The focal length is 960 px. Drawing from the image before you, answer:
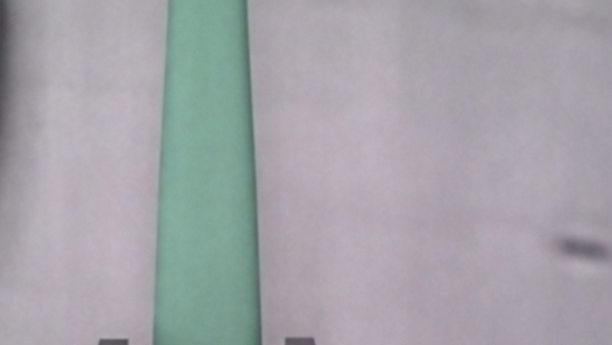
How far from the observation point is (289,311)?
0.18 m

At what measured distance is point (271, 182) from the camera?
18.4 centimetres

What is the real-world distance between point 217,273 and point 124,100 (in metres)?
0.07

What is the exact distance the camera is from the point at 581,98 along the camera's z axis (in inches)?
7.43

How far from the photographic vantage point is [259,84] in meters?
0.18

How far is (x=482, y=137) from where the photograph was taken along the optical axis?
0.19 metres

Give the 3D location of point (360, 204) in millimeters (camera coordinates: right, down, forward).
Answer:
(10, 6, 185)

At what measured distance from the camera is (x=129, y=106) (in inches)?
7.13

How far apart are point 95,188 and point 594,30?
0.10 meters

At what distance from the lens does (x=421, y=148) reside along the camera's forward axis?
0.19m

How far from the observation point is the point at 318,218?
0.605 feet

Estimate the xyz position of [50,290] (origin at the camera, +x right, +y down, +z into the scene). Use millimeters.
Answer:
(-49, 23, 180)

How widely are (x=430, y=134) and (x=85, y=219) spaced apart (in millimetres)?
68

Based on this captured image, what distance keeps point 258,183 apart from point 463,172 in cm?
3.9

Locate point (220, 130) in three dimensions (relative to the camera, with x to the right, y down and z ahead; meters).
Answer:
(-0.011, -0.005, 0.125)

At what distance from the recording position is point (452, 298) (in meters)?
0.19
